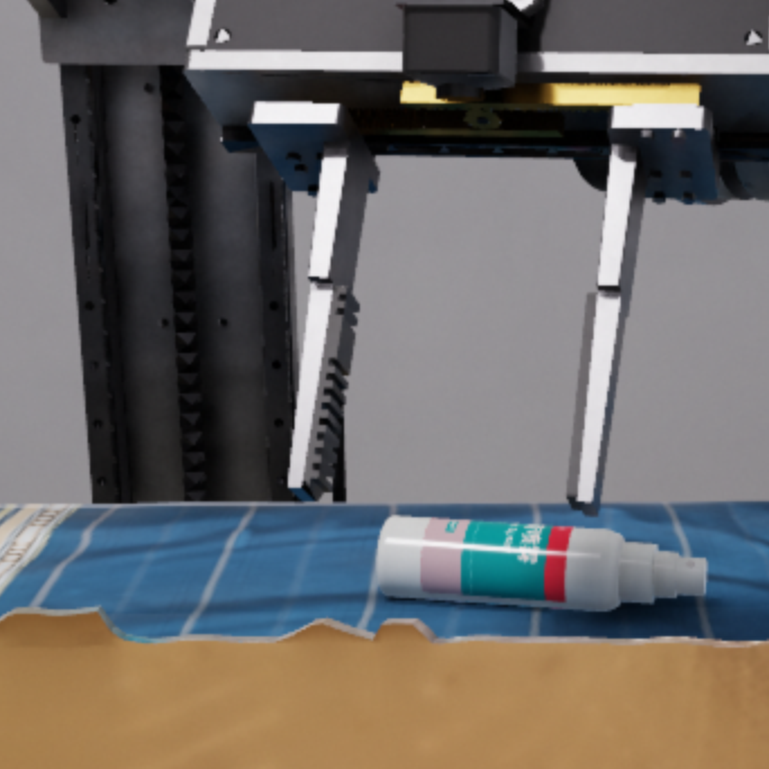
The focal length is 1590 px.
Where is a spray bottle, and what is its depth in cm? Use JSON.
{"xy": [583, 574], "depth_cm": 64.1}
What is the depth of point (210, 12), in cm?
42.4
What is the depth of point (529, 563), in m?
0.644
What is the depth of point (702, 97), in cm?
40.9
